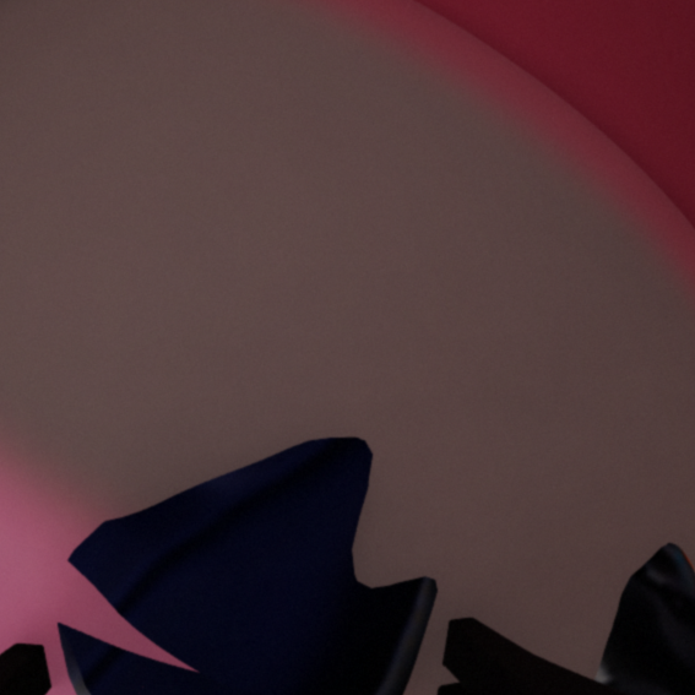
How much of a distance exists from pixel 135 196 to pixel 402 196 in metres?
0.040

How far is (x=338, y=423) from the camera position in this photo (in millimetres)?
87

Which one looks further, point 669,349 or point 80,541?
point 669,349

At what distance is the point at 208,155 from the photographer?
0.261 feet

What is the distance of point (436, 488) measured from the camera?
0.298 ft

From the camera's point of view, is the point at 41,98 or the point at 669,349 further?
the point at 669,349

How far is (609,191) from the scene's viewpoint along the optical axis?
3.72 inches

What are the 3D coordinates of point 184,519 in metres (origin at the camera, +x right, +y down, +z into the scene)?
(-0.023, 0.025, 0.077)

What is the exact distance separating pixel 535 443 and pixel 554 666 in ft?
0.122

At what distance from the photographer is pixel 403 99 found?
3.36 inches

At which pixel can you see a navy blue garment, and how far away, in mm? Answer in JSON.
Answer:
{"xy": [258, 549], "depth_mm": 73}

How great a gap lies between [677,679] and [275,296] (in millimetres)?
114

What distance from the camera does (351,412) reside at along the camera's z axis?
0.087 m

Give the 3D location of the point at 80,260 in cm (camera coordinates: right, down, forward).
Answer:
(-3.8, -1.4, 7.7)

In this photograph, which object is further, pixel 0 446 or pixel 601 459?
pixel 601 459

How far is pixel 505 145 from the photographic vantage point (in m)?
0.090

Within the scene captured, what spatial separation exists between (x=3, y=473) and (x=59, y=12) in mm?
75

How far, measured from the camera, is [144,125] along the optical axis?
7.7cm
